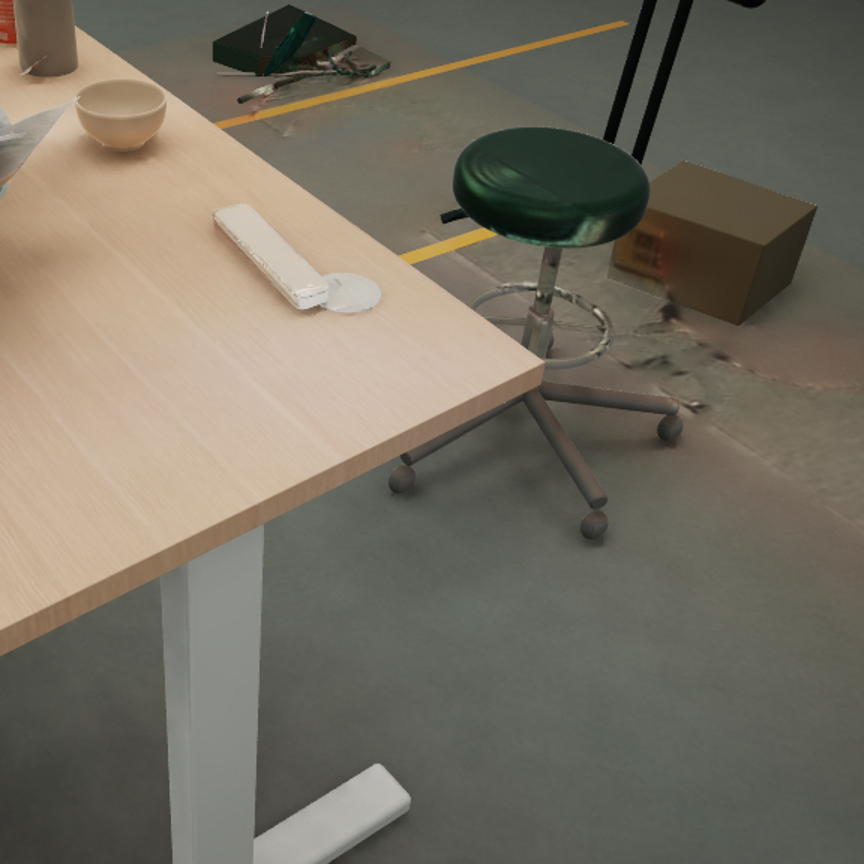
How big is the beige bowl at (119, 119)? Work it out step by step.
True size: about 9.4 cm
Opposite edges: (76, 114), (164, 114)
Apparent size = 164 - 76 = 88 px
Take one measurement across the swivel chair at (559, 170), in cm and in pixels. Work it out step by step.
True size: about 27.9 cm
Opposite edges: (465, 147), (649, 192)
Apparent size = sqrt((649 - 465)^2 + (192 - 147)^2) = 189 px
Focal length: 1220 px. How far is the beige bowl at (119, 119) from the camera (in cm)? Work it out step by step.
Depth = focal length * true size / apparent size = 1220 * 9.4 / 88 = 130.3 cm
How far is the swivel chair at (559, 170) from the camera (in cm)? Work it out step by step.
Depth = focal length * true size / apparent size = 1220 * 27.9 / 189 = 180.1 cm
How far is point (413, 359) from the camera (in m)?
1.058
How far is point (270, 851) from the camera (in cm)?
147.0
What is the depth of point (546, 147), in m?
1.846
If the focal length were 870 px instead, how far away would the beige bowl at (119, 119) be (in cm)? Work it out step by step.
Depth = focal length * true size / apparent size = 870 * 9.4 / 88 = 92.9 cm
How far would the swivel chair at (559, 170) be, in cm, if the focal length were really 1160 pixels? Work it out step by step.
Depth = focal length * true size / apparent size = 1160 * 27.9 / 189 = 171.2 cm
